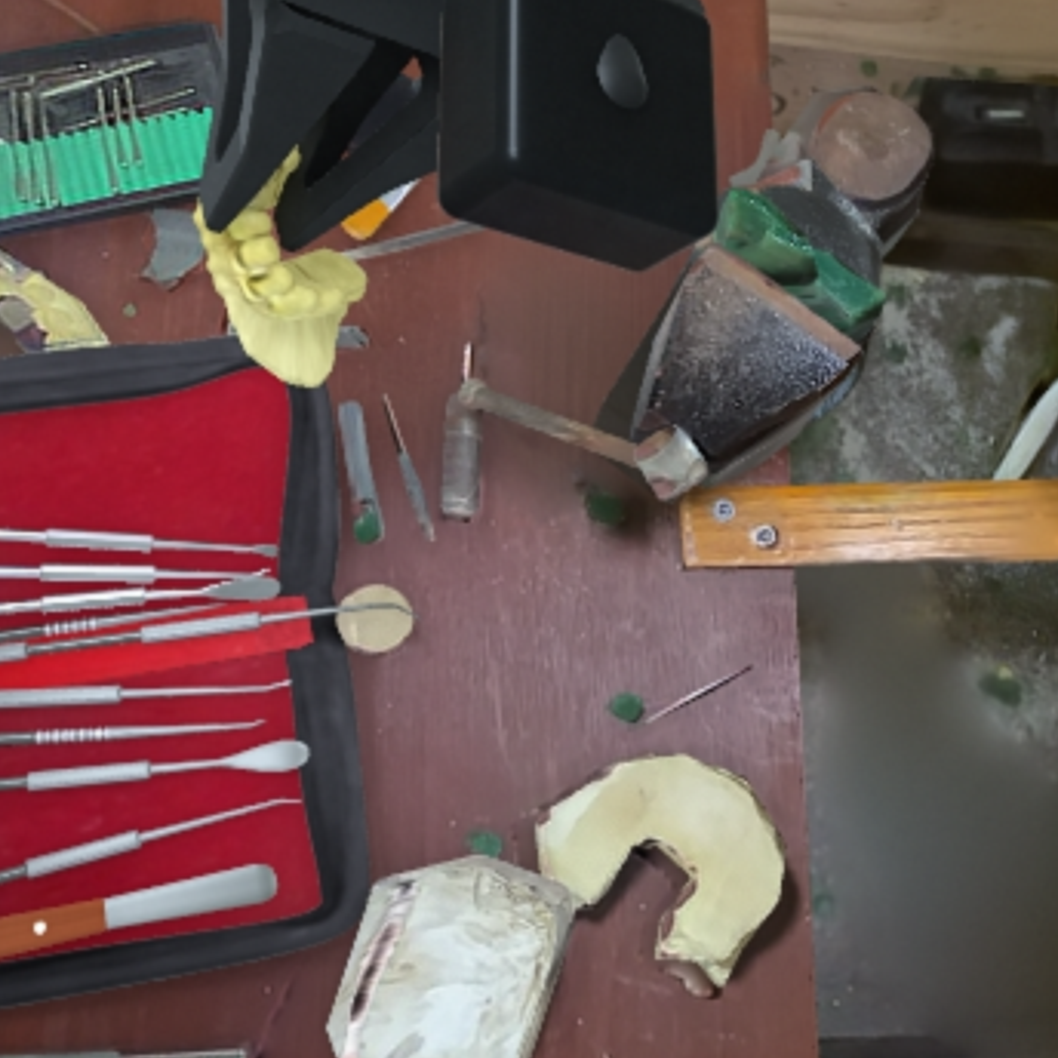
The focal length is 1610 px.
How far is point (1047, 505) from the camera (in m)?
0.54
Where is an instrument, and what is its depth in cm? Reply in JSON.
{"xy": [256, 887], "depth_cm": 45.3}
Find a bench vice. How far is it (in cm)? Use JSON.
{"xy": [705, 419], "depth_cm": 45.9}
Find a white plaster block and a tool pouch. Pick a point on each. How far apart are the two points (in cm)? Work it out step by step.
White plaster block: at (453, 1050), depth ≈ 41.8 cm
Tool pouch: at (321, 847), depth ≈ 45.7 cm
Offset across the image ≈ 6.0 cm
Depth offset = 45.7 − 41.8 = 3.9 cm
Total distance = √(offset across the image² + depth offset²) = √(6.0² + 3.9²) = 7.2 cm
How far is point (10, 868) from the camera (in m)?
0.44
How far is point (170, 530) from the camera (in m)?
0.47
